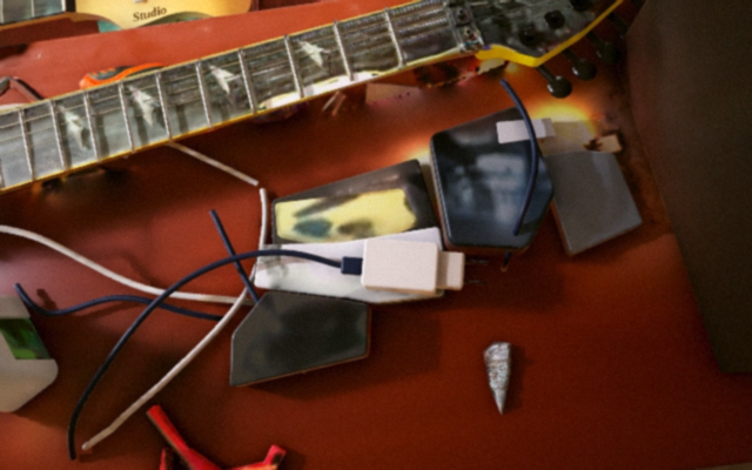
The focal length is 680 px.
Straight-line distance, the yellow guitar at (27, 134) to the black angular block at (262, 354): 199 millimeters.
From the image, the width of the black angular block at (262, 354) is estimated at 50 millimeters.
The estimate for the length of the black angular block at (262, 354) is 88 millimeters.
